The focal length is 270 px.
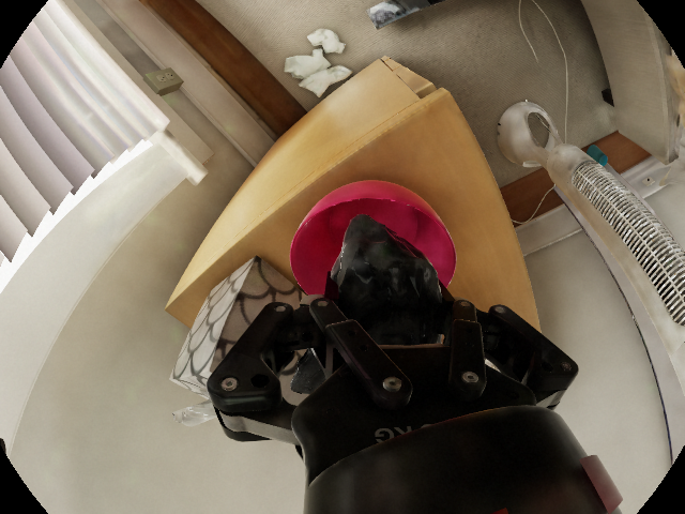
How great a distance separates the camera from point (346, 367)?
0.085 meters

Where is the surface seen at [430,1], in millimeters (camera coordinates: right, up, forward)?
(233, 673, 454)

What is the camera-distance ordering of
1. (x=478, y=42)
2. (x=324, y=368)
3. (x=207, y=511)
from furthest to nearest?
(x=478, y=42) > (x=207, y=511) > (x=324, y=368)

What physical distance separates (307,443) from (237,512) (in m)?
0.544

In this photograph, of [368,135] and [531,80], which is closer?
[368,135]

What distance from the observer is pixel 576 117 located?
664mm

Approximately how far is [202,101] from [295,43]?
13.93 inches

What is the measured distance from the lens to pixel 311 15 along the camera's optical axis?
1.983ft

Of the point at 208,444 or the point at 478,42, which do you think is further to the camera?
the point at 478,42

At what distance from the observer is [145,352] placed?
0.351 meters

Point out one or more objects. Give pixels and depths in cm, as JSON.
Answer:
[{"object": "tissue", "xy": [326, 34], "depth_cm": 63.0}, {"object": "white tower fan", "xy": [632, 239], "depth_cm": 30.4}]

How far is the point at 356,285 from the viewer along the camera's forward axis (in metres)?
0.137

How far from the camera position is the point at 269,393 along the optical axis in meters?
0.069

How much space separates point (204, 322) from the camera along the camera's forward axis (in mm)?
235

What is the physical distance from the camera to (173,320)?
424 millimetres

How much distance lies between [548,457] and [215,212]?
2.279 ft

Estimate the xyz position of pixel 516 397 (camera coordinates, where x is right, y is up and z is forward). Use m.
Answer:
(0.057, -0.046, 0.067)

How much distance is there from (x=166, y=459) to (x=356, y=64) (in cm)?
110.2
